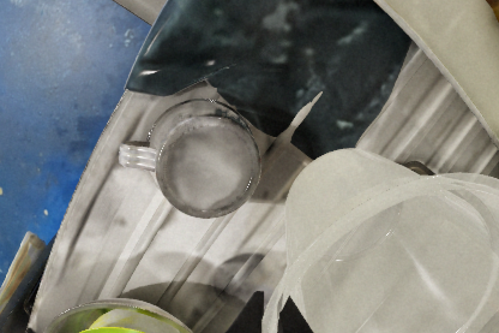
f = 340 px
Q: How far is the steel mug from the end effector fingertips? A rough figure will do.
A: Approx. 0.12 m.
